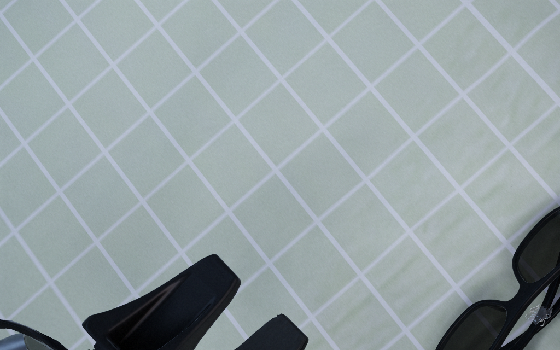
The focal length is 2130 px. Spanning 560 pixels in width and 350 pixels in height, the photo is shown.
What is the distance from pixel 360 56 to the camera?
1333 mm

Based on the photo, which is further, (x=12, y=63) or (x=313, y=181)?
(x=12, y=63)

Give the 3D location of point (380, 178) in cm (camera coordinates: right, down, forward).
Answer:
(6.1, 0.2, 129.8)

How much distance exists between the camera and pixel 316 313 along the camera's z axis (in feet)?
4.205

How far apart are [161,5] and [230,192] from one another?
5.84 inches

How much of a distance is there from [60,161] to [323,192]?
18.9cm

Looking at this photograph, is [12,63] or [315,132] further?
[12,63]

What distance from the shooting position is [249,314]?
4.259ft

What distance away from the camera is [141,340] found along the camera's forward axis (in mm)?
1026

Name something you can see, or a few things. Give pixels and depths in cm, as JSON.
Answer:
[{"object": "black glasses", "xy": [543, 255], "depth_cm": 121.6}]

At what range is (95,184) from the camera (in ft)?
4.505

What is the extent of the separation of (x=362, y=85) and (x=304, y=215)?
0.295 ft

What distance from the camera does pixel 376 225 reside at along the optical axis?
4.223 ft

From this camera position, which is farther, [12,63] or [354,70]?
[12,63]

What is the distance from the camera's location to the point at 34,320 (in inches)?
53.32

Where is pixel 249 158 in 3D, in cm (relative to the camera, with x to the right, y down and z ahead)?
(-1.9, -1.0, 133.7)

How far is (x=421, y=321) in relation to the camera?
1.254m

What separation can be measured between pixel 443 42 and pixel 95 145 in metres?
0.239
